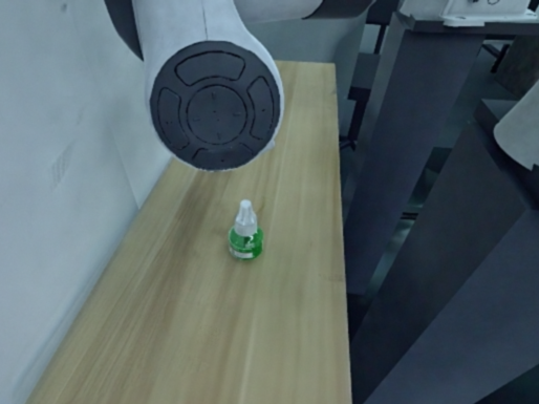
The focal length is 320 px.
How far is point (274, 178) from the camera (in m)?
0.54
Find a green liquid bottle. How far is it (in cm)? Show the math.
Location: (251, 243)
Opposite edges: (228, 242), (263, 242)
Size in pixels = 263 - 228 = 35 px
Actual size ~ 4.4 cm
Distance = focal length * actual size / size in pixels = 320 * 4.4 / 35 = 40.2 cm
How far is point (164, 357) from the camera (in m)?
0.33
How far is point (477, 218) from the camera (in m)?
0.29
